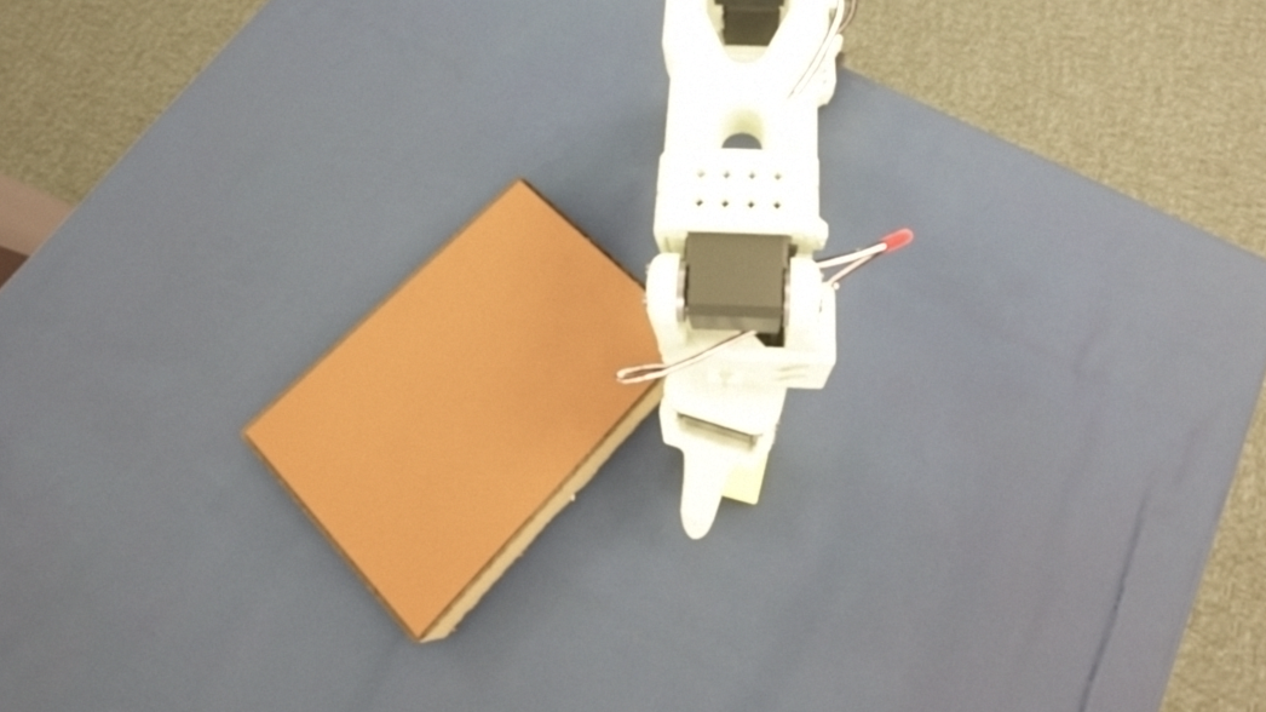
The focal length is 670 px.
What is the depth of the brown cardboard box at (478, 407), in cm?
41.1
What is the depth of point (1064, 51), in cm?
137.9
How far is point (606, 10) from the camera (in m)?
0.535
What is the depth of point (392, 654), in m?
0.384
